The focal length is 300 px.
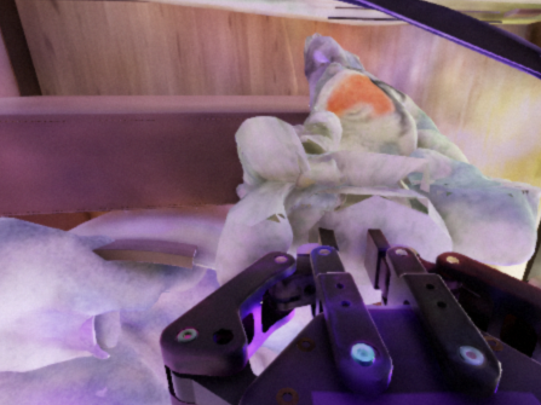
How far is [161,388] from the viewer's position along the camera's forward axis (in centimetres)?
35.8

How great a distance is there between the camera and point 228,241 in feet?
0.463

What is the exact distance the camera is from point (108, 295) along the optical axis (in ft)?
0.824

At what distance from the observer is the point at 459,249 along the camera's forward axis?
0.171 m

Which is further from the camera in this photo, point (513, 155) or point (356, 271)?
point (513, 155)

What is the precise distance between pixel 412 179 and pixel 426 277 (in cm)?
10.2

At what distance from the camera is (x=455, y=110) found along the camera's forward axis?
3.404 ft

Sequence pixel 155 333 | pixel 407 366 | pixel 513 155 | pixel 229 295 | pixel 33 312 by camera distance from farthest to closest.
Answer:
pixel 513 155, pixel 155 333, pixel 33 312, pixel 229 295, pixel 407 366

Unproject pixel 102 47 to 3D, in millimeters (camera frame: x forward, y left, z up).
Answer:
(887, 467, 434)

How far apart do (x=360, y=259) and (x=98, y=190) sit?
291mm

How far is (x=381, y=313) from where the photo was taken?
90 millimetres

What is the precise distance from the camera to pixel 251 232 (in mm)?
136

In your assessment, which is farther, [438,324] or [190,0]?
[190,0]

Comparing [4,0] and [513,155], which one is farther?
[513,155]

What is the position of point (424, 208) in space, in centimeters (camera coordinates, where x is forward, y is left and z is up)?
(17.1, -9.1, -0.4)

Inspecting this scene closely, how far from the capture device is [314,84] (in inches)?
12.43

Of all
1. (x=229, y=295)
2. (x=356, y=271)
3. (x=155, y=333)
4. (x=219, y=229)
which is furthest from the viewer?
(x=155, y=333)

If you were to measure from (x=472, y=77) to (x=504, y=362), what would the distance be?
1.226m

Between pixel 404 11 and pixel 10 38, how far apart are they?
3.478 ft

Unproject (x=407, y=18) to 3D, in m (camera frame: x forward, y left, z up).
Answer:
(0.086, -0.040, 0.053)

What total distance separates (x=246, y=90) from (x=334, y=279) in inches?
37.15

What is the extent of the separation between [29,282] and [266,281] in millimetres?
205

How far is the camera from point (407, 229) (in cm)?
14.9
